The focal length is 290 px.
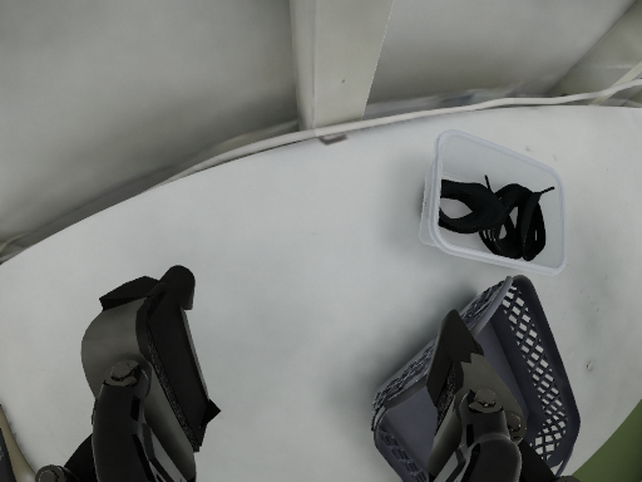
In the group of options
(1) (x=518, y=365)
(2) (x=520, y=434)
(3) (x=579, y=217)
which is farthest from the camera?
(3) (x=579, y=217)

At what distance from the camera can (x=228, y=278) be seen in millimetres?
224

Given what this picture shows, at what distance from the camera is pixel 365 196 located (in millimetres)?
240

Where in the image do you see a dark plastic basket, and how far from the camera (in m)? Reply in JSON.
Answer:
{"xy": [509, 364], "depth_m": 0.212}

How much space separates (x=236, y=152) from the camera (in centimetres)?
24.4

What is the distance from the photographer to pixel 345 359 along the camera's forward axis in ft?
0.706

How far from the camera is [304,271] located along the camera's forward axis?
0.227m

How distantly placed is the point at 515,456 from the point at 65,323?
1.161 feet

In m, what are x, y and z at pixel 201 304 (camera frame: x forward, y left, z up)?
(0.220, 0.099, -0.053)

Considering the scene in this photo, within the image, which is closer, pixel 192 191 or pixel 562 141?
pixel 192 191

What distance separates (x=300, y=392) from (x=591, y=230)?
1.252ft

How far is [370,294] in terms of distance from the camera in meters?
0.225

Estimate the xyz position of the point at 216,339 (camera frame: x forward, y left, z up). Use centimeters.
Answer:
(21.5, 8.6, -8.1)

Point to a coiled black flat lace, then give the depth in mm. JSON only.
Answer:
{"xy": [519, 196], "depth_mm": 227}

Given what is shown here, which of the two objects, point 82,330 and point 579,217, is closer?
point 82,330

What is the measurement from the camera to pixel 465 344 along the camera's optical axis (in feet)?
0.257

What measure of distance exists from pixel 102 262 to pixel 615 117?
0.802 metres

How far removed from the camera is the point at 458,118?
0.854 feet

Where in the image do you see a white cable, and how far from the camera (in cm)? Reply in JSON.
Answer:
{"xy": [393, 118], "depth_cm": 24.5}

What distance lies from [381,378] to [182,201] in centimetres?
23.0
